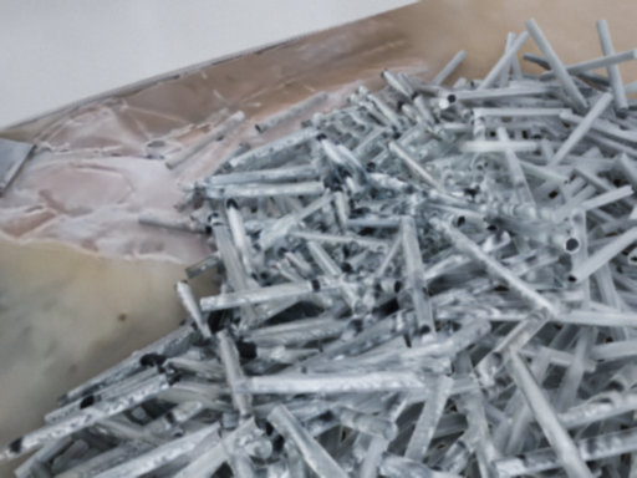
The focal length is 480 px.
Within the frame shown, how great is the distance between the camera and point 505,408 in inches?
3.83

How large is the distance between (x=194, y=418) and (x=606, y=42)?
0.591ft

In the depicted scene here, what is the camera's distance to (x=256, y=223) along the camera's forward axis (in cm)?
13.6

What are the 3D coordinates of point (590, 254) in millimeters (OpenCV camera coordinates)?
(75, 4, 132)

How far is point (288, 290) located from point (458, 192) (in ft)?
0.18

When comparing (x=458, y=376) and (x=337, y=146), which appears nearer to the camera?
(x=458, y=376)

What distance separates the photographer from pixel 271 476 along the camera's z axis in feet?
0.28

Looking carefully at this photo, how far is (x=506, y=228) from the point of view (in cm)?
13.0

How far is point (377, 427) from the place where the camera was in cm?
8.4

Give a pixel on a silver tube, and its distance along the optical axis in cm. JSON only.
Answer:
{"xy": [149, 390], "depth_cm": 9.9}

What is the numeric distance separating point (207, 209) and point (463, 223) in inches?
2.88

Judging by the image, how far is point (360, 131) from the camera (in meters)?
0.17

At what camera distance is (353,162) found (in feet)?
0.49

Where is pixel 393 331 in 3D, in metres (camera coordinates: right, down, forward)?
(0.016, 0.020, 0.105)

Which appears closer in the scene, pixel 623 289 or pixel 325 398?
pixel 325 398

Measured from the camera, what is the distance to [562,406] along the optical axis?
0.10 m

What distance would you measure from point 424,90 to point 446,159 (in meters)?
0.04
